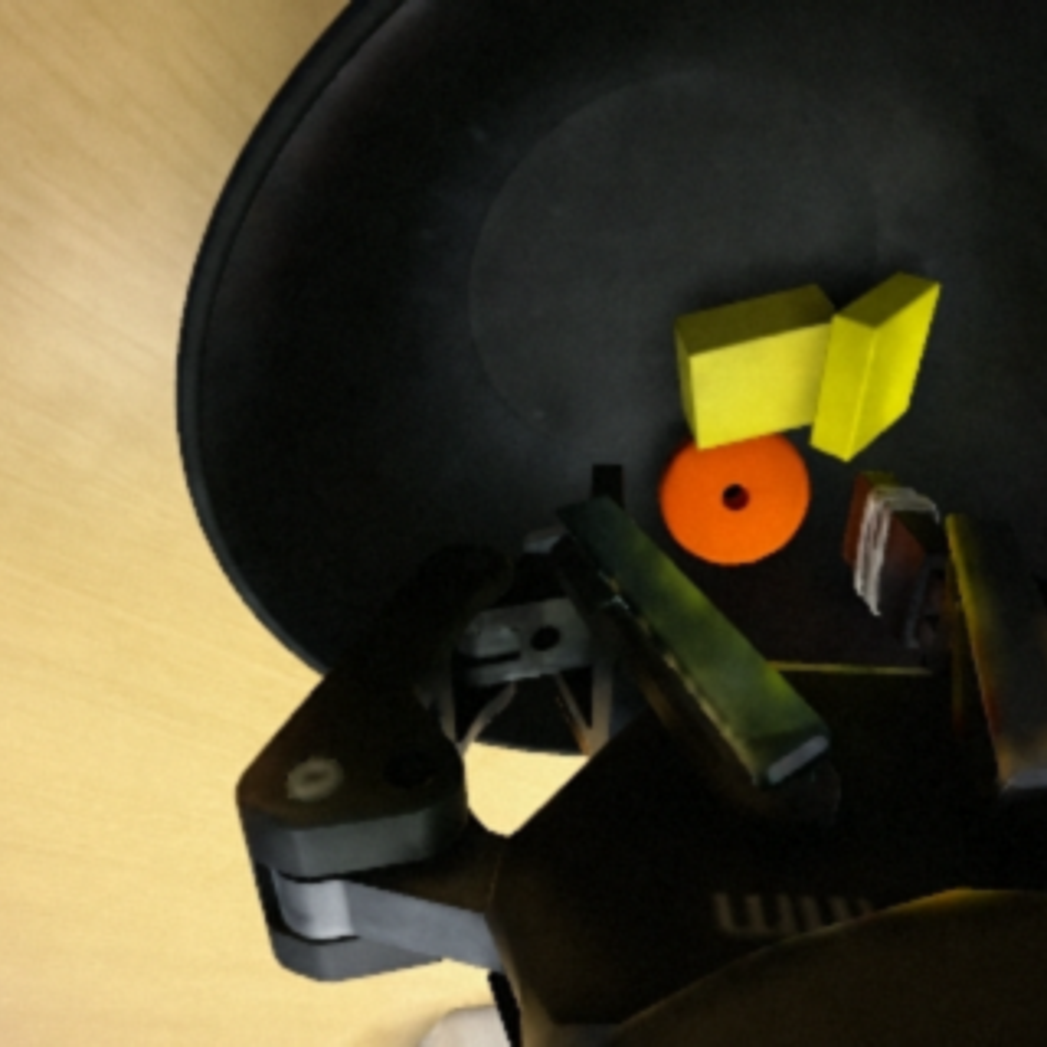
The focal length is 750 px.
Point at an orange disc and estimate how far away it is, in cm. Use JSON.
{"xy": [747, 541], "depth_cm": 18.9}
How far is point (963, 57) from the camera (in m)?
0.12
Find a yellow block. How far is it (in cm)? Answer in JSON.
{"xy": [763, 381], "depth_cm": 16.3}
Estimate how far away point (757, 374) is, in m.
0.16
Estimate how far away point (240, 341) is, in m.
0.10
